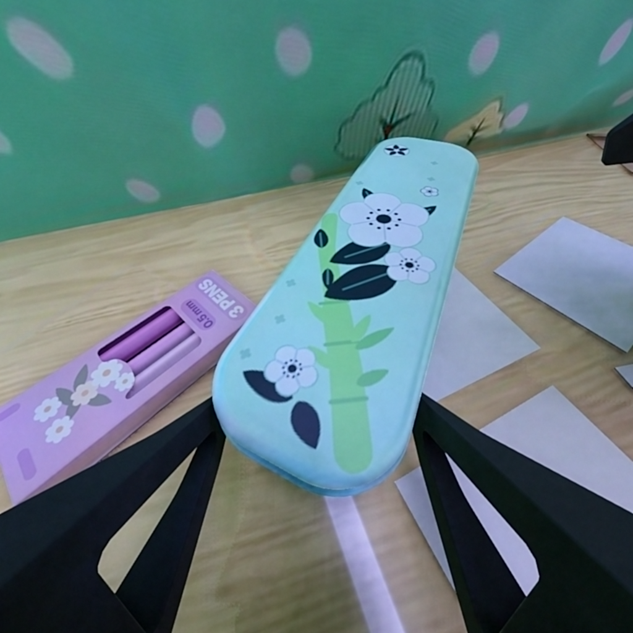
In the image seen by the wrist camera, must the arm shift upward or downward to aim at the spot at pixel x=600, y=163? -> up
Sideways and up-down adjustment to point the claw at the white card at x=598, y=276? No need to be exact. -> right by 0.21 m and up by 0.02 m
nearest to the jaws — the spot at pixel x=271, y=297 or the magenta pen at x=139, y=340? -> the spot at pixel x=271, y=297
Is the white card at x=598, y=276 still farther away than 0.074 m along the line the tool tip is pointing? -> yes
